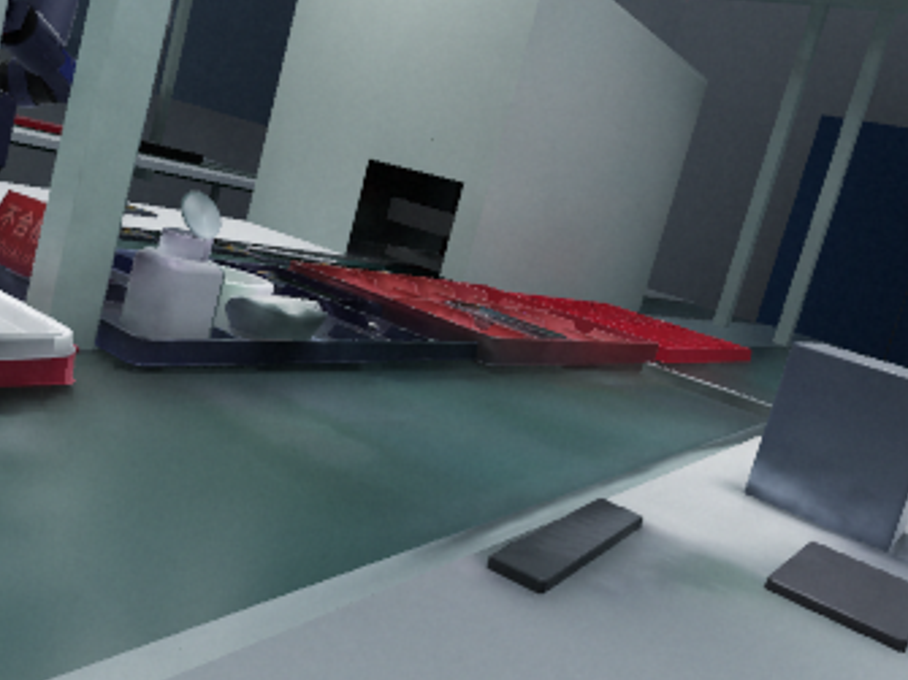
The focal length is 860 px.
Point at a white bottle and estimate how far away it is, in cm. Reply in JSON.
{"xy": [158, 296], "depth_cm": 66.7}
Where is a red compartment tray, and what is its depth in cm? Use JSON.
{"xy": [597, 342], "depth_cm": 122.7}
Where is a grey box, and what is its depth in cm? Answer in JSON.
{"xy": [868, 461], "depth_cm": 64.9}
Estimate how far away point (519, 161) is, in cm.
165.4
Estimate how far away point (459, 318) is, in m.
1.167
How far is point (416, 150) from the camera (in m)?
1.695
